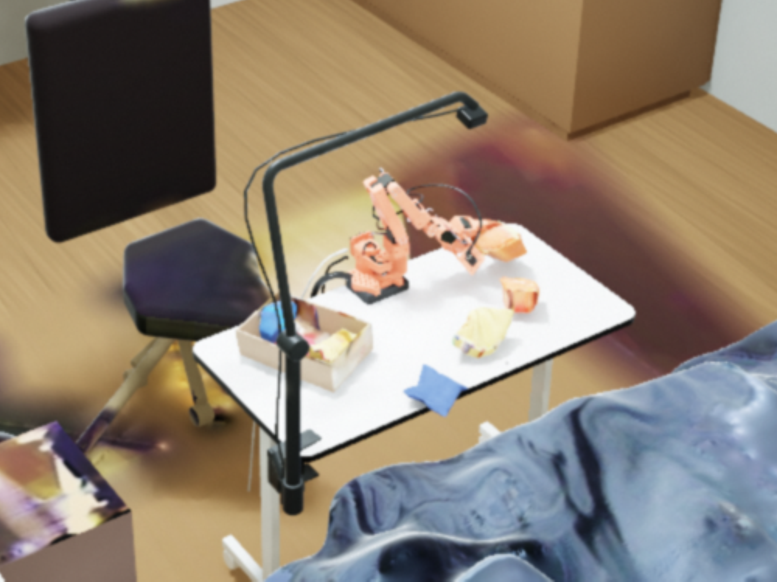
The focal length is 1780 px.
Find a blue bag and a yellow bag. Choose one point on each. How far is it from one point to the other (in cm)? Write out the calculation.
Blue bag: pixel (432, 393), depth ≈ 322.9 cm
Yellow bag: pixel (480, 336), depth ≈ 333.0 cm
Offset across the image ≈ 14.0 cm
Depth offset = 333.0 - 322.9 = 10.1 cm
Total distance = sqrt(offset across the image^2 + depth offset^2) = sqrt(14.0^2 + 10.1^2) = 17.3 cm
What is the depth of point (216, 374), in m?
3.316
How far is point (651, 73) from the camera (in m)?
5.161
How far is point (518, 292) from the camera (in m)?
3.416
